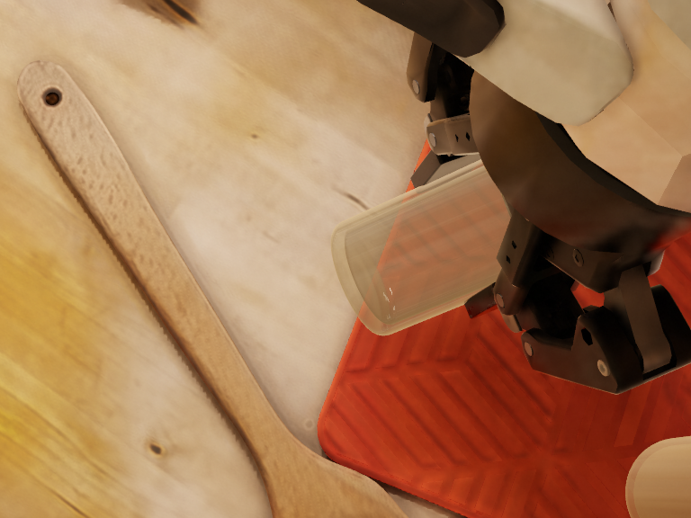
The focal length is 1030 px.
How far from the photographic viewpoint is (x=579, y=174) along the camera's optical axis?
22.9cm

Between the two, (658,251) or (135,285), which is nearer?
(658,251)

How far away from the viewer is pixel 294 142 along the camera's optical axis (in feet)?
1.537

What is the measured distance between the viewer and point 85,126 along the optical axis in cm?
46.1

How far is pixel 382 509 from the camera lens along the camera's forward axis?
1.398 ft

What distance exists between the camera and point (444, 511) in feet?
1.430

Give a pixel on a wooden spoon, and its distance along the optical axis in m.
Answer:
[54,96], 0.464 m

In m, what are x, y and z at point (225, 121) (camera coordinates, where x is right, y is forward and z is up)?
(-0.055, 0.470, 0.063)

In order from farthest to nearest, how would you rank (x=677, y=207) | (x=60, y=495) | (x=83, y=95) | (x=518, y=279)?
1. (x=83, y=95)
2. (x=60, y=495)
3. (x=518, y=279)
4. (x=677, y=207)

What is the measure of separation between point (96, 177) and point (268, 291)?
0.092 metres

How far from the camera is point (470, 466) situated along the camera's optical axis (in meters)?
0.436

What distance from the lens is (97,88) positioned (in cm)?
47.1

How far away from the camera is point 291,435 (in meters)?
0.432

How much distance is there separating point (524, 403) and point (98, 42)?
254 millimetres

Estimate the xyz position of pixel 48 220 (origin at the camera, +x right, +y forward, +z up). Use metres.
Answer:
(-0.133, 0.457, 0.017)

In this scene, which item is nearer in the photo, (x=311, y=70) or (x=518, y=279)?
(x=518, y=279)

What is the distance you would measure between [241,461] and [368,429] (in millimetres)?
56

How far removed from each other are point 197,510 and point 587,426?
0.169m
